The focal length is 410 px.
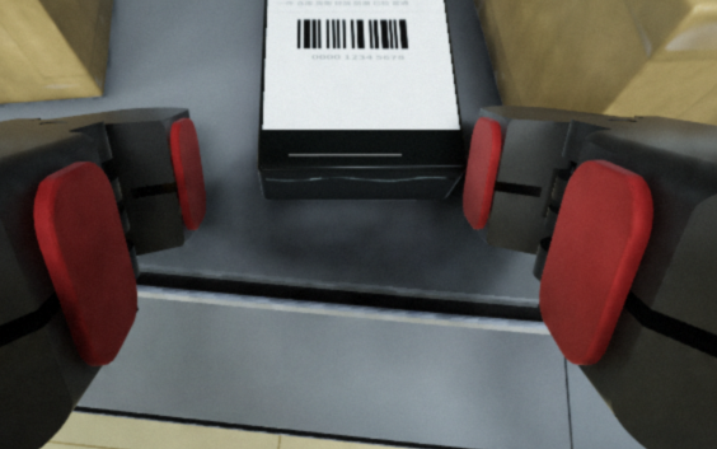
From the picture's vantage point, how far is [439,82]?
0.579 ft

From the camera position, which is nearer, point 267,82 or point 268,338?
point 267,82

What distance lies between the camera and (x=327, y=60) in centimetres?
17.8

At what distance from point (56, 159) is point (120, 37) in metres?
0.19

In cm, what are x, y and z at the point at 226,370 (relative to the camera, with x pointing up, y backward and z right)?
(-22.2, -57.3, -19.9)

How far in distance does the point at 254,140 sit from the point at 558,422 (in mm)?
603

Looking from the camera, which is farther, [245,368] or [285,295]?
[245,368]

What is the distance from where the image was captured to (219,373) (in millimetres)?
570

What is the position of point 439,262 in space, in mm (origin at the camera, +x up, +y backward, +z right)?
(-18, -170, 31)

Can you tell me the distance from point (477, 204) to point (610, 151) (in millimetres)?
65

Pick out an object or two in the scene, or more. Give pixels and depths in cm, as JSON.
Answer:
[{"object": "flat black box", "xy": [352, 84], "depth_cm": 17.3}]

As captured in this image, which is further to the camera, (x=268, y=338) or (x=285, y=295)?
(x=268, y=338)

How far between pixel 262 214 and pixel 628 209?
136 mm

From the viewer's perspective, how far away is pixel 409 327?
62.3 centimetres

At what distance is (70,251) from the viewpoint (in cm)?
6.1

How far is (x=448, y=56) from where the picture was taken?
0.599 feet

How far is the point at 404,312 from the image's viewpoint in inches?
6.26

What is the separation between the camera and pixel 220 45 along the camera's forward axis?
0.718 feet
